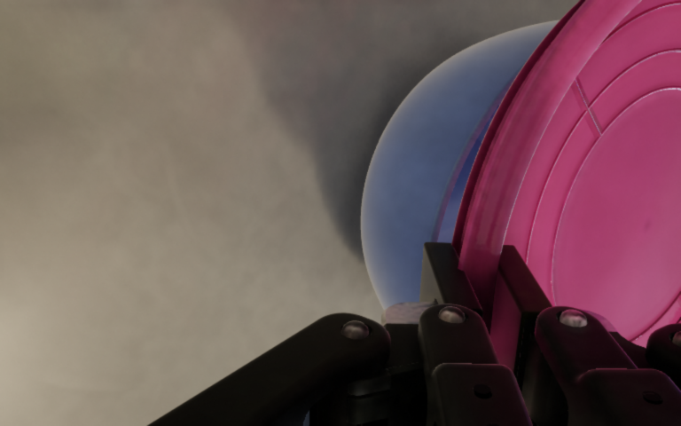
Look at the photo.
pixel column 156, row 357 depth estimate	24.2 cm
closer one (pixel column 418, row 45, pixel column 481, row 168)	pixel column 481, row 168
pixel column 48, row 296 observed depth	21.3 cm
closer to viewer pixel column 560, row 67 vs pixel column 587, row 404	pixel column 587, row 404
